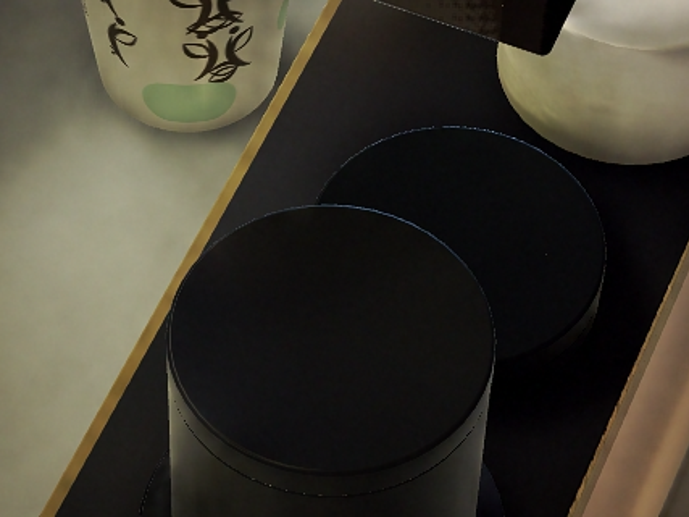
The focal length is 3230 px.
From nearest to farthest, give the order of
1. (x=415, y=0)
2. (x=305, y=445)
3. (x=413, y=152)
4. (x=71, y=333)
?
1. (x=415, y=0)
2. (x=305, y=445)
3. (x=413, y=152)
4. (x=71, y=333)

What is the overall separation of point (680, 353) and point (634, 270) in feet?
0.219

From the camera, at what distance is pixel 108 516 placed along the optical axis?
741 mm

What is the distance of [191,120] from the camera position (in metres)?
1.049

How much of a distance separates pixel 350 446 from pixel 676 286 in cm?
15.5

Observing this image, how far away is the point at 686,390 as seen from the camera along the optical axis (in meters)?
0.899

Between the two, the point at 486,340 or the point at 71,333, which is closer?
the point at 486,340

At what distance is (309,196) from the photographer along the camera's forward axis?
31.40 inches

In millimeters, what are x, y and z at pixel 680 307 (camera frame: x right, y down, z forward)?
(84, 12, 810)

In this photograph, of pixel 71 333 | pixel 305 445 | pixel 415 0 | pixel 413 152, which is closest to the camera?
pixel 415 0

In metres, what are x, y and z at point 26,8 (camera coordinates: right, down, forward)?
(-0.107, -0.084, 1.085)

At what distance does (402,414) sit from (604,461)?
0.370 ft

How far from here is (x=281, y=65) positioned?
107.4cm

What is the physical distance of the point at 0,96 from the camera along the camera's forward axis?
106.3 cm

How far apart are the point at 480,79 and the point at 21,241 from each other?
9.91 inches

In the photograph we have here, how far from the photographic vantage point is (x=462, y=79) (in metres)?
0.821

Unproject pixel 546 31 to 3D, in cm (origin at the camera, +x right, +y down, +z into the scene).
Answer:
(1.9, -2.2, 31.0)

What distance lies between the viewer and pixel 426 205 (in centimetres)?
77.8

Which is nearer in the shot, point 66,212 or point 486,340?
point 486,340

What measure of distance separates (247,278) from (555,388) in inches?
4.45

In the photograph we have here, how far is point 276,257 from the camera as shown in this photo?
685 mm

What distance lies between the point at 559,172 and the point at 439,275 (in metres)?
0.109
